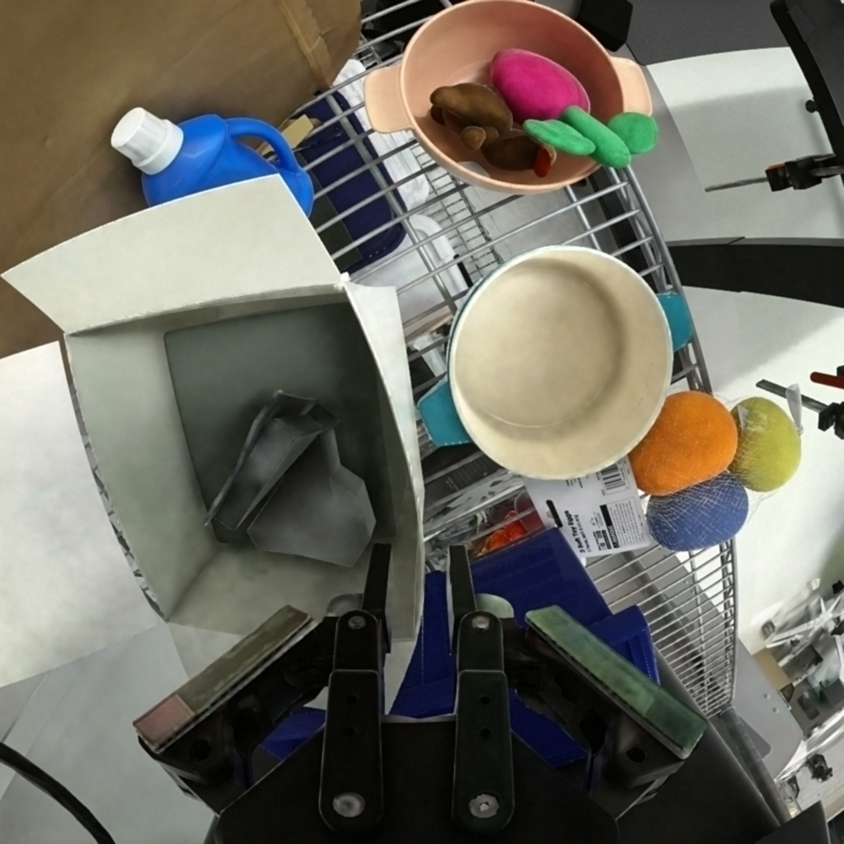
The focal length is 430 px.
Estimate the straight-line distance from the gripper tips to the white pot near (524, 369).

15.4 centimetres

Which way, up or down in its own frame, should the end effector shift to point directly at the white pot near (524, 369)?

up

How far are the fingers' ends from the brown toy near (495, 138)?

20.2 centimetres

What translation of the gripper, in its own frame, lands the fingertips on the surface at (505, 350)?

right 5.3 centimetres; up 5.9 centimetres; forward 13.1 centimetres

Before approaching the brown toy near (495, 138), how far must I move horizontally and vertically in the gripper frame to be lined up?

right 3.8 centimetres; up 17.9 centimetres

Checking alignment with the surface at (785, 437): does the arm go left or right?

right

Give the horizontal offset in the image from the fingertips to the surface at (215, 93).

left 9.8 centimetres

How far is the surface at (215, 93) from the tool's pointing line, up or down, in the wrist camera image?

up 20.4 centimetres

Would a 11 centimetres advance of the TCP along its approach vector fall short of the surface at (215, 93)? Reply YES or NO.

NO

